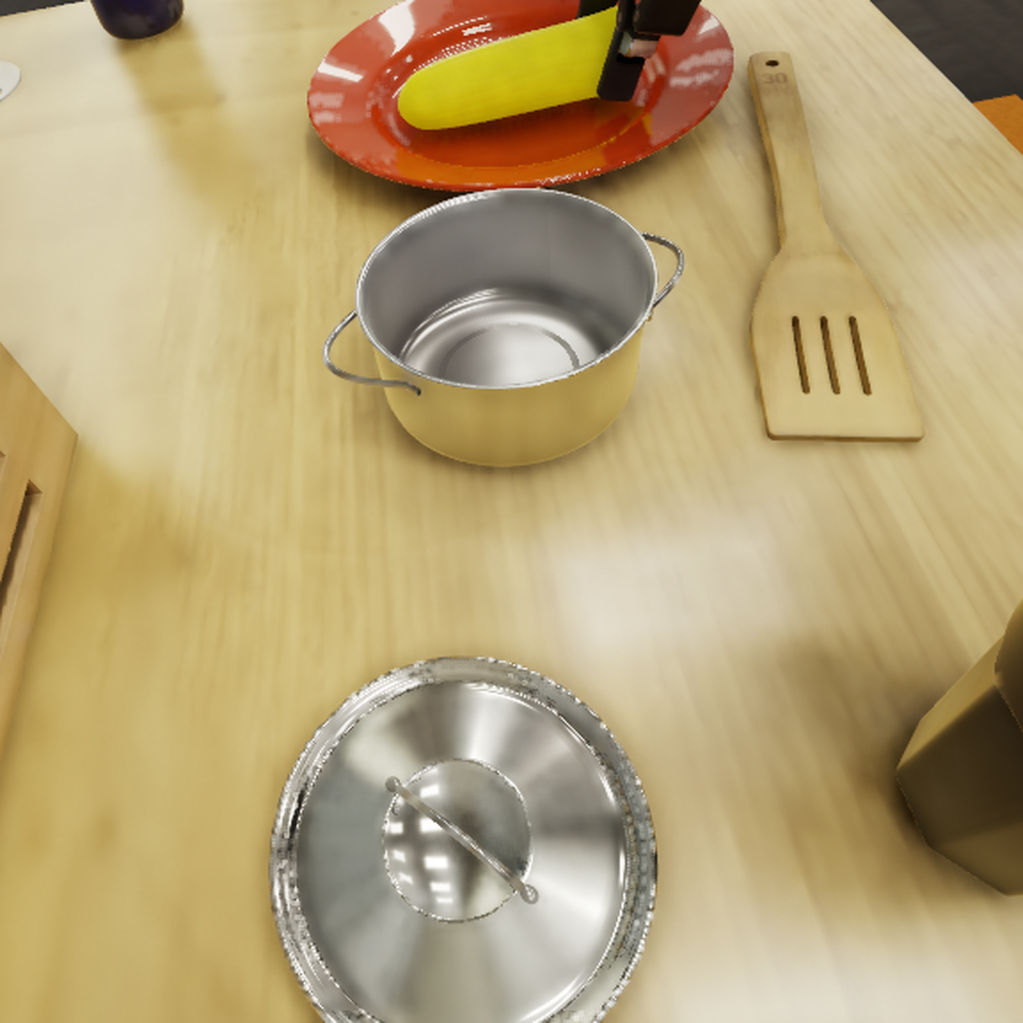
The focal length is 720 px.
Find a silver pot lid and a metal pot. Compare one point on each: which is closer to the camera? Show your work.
Silver pot lid: pixel (437, 801), depth ~ 23.2 cm
Metal pot: pixel (521, 274), depth ~ 35.5 cm
Compare the depths: 23.2 < 35.5
Answer: silver pot lid
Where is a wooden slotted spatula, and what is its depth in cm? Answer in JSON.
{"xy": [814, 270], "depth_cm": 33.5}
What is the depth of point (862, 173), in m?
0.383
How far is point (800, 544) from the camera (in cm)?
27.0
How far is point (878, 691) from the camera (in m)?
0.237
